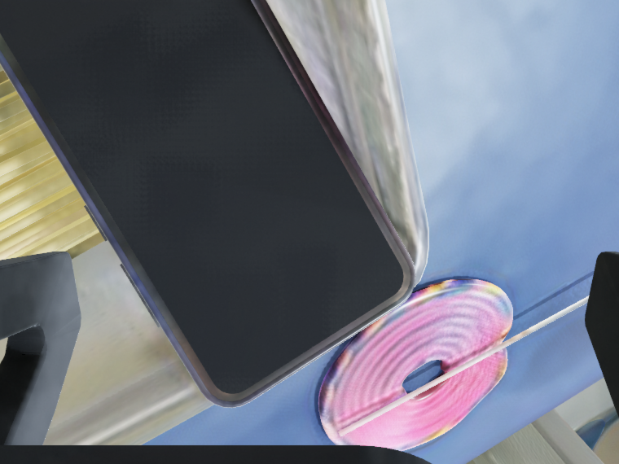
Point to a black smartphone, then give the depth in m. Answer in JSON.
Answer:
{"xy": [289, 231], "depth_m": 0.200}

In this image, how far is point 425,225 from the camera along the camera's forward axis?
20.9 cm

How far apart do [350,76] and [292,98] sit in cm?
2.3

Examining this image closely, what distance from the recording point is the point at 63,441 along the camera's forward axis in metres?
0.209

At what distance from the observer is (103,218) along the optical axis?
0.619 feet

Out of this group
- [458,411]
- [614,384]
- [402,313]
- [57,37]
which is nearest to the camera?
[614,384]

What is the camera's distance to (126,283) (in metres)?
0.244

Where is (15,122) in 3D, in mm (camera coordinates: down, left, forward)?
(-37, 100, 220)

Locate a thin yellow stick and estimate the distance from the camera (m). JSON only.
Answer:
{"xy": [18, 159], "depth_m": 0.212}

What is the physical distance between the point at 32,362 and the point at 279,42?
0.134 metres

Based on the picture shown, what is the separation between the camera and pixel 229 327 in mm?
196

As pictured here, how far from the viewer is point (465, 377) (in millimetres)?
440

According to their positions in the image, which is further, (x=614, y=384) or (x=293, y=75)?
(x=293, y=75)

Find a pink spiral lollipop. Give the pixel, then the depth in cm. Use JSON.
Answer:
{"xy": [353, 406], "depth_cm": 40.6}

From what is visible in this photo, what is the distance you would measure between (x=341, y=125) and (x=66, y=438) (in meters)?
0.135

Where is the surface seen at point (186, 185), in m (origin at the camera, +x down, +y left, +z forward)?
(-0.014, 0.037, 0.193)

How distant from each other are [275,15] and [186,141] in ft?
0.169

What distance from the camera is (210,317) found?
0.194 meters

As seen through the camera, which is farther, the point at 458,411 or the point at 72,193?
the point at 458,411

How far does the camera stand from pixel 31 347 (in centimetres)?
9.8
